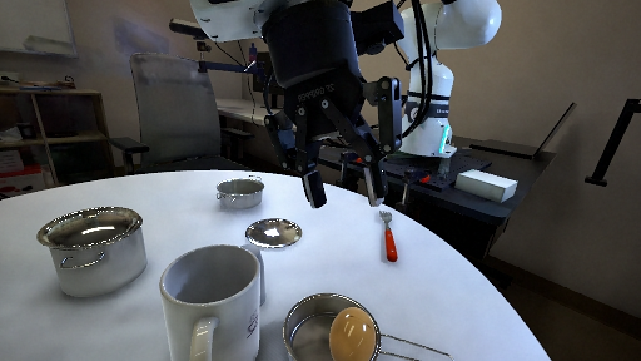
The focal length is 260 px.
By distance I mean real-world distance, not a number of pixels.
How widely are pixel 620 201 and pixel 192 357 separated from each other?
1.783 metres

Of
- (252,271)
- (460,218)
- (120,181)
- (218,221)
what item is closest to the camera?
(252,271)

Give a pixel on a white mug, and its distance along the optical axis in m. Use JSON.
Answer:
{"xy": [215, 306], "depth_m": 0.201}

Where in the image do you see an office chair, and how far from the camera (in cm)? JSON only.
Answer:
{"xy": [174, 79], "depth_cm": 140.8}

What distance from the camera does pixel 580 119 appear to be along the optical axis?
1.248 metres

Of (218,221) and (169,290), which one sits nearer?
(169,290)

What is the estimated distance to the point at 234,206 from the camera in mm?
543

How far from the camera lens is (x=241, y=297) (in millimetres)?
213

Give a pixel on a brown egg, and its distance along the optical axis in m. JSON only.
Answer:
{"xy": [357, 324], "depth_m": 0.254}

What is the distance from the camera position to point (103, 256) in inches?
11.71

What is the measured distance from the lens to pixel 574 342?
1.198 meters

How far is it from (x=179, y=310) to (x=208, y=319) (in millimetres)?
23

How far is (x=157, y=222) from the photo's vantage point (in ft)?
1.578

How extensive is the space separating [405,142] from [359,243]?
406 millimetres

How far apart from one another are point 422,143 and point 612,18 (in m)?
1.185

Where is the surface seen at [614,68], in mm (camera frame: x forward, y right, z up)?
(1147, 1271, 485)

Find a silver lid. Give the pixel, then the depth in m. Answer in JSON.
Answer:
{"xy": [273, 238], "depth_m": 0.457}

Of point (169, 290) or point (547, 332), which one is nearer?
point (169, 290)

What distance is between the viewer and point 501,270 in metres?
1.598

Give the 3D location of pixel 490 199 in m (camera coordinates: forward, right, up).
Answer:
(0.611, 0.391, -0.045)

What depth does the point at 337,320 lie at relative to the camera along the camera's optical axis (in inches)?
10.43
